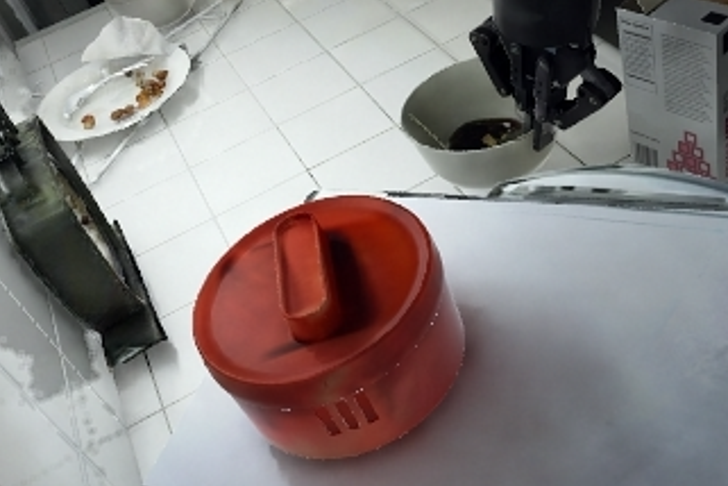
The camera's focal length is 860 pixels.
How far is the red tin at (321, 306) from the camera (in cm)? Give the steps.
Physical size ~ 12.3 cm
Opposite edges: (276, 216), (389, 442)
Apparent size = sqrt((389 - 276)**2 + (442 - 216)**2) = 253 px
Distance from the camera = focal length * physical size / apparent size = 860 * 12.3 / 253 = 41.8 cm
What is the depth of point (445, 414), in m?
0.410
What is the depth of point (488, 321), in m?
0.443
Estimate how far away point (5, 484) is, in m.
0.430
